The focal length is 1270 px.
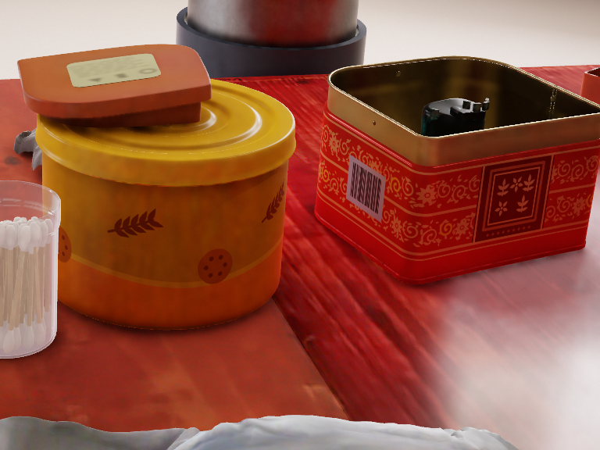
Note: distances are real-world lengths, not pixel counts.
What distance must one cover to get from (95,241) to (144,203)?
0.04 metres

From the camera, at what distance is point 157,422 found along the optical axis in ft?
1.96

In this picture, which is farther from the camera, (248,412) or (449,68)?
(449,68)

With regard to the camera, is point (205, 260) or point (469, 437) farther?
point (205, 260)

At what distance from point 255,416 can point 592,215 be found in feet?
1.15

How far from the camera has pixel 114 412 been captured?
60.1 centimetres

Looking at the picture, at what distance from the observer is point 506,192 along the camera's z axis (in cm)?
75.3

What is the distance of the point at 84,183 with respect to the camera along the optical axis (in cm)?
64.9

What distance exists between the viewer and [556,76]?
45.30 inches

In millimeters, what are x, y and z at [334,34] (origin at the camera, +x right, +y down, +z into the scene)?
(31, -171, 1144)

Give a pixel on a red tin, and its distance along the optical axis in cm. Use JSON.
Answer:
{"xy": [405, 175], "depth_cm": 72.5}

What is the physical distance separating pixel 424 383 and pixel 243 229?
4.85 inches

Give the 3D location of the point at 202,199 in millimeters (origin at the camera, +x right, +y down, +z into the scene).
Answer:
(-49, -13, 646)

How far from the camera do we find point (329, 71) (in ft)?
3.75

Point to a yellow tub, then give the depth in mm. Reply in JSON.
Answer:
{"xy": [241, 125], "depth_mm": 684}

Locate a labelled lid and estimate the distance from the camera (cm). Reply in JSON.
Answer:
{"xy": [91, 99], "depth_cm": 65.6}

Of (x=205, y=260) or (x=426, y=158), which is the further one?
(x=426, y=158)

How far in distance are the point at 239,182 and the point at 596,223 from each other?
0.987ft

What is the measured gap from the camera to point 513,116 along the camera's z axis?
854 mm

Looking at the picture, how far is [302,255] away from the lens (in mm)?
772
